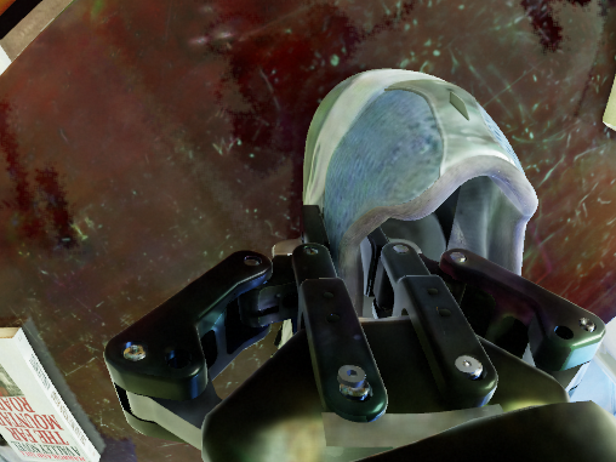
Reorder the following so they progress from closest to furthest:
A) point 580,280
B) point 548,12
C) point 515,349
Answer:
point 515,349 < point 548,12 < point 580,280

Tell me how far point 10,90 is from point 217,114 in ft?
0.482

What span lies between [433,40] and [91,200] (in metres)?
0.245

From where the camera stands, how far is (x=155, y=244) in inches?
10.61

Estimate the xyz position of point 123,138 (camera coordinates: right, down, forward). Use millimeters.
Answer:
(-115, -57, 239)

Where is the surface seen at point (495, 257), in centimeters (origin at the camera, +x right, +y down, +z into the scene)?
(7.3, 1.1, 15.3)

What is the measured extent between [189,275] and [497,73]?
250 mm

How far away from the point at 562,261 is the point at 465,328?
27.7cm

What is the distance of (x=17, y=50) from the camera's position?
2.774 feet

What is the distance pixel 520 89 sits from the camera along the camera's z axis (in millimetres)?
247

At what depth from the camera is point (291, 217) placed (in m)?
0.270

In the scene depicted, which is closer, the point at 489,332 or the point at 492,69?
the point at 489,332

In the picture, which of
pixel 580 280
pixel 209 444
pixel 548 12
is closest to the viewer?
pixel 209 444

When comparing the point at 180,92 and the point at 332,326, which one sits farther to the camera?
the point at 180,92

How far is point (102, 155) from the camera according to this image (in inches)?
9.51

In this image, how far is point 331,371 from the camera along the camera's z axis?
0.080 metres

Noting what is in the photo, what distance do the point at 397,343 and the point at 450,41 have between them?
0.682 feet

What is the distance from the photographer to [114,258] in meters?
0.272

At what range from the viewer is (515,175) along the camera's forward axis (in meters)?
0.110

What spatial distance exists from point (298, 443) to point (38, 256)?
28.1cm

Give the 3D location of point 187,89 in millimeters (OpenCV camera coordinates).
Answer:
(-71, -84, 230)

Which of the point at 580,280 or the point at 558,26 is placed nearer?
the point at 558,26

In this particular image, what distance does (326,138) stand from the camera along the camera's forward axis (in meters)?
0.173
